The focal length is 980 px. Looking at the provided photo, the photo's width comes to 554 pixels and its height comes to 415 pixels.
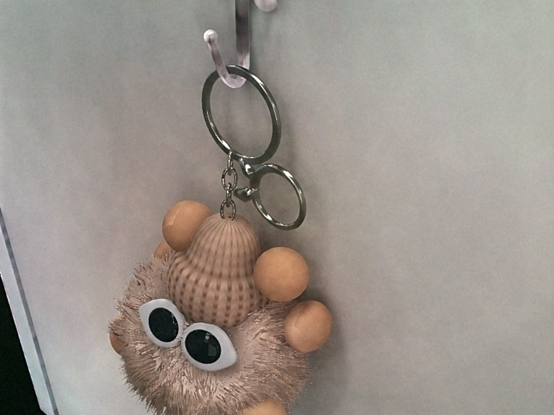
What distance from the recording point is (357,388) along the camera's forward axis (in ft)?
1.054

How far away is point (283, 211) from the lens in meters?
0.303

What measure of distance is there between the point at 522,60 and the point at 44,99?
222 mm

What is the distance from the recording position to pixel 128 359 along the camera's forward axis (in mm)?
313

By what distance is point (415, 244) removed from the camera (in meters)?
0.266

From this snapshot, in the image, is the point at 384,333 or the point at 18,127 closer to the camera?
the point at 384,333

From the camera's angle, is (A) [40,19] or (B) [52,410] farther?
(B) [52,410]

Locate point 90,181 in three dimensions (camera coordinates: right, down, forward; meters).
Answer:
(-0.074, -0.010, 0.387)

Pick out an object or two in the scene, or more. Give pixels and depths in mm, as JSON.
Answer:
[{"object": "plush keychain", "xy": [190, 311], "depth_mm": 298}]

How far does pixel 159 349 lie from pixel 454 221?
110 mm

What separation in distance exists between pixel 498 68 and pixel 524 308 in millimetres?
66

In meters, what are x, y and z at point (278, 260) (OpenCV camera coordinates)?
(0.000, 0.016, 0.288)

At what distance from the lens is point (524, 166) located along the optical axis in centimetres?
22.6

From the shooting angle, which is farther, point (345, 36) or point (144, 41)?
point (144, 41)

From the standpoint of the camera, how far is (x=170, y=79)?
0.312m

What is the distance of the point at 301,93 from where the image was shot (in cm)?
27.0

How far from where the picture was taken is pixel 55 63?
36.1 cm

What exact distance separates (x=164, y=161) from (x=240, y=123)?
0.052 meters
